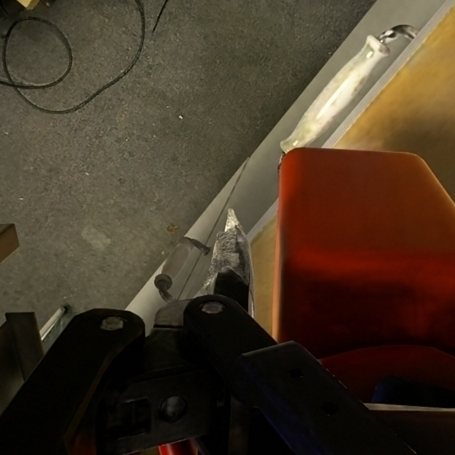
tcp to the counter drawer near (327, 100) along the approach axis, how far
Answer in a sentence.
Along where the gripper points, the separation between its tips and the counter drawer near (327, 100) is 9.6 inches.

